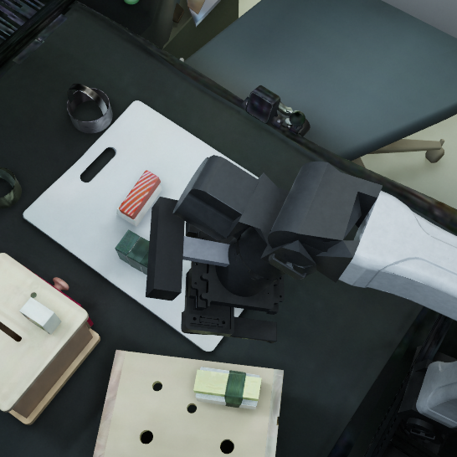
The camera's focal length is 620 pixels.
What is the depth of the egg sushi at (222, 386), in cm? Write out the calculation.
Physical span ≈ 7.5 cm
Edge pixels: (195, 382), (259, 393)
Span in pixels = √((259 - 195)² + (393 - 382)²) = 65 px
Distance = focal length × physical span / span in pixels = 620 × 7.5 / 65 = 71.5 cm
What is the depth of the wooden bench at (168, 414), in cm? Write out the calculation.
Physical span ≈ 20.6 cm
Edge pixels: (103, 407), (277, 428)
Span in pixels = √((277 - 103)² + (428 - 407)²) = 175 px
Distance = focal length × physical span / span in pixels = 620 × 20.6 / 175 = 73.0 cm
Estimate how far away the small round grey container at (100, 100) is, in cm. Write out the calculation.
Physical span ≈ 7.4 cm
Edge pixels: (67, 108), (111, 108)
Span in pixels = 111 - 67 = 44 px
Distance = focal length × physical span / span in pixels = 620 × 7.4 / 44 = 104.3 cm
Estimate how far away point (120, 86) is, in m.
1.06
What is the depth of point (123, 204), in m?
0.93
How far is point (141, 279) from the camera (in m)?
0.92
